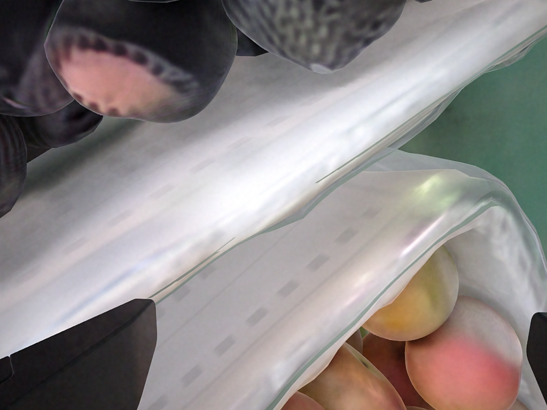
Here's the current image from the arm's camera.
- Distance of point (285, 108) from the lens in m? A rough figure will do.
- 0.27 meters.
- Find the depth of point (416, 83). (Unit: m) A rough figure will do.
- 0.23 meters.
- Which one is more in the foreground, point (85, 408) or point (39, 139)?
- Point (85, 408).
- hey which is further back, point (59, 151) or point (470, 3)
- Point (59, 151).
- In the actual world, point (104, 219) is how far from point (285, 108) in m? A rough figure will do.
- 0.11 meters.
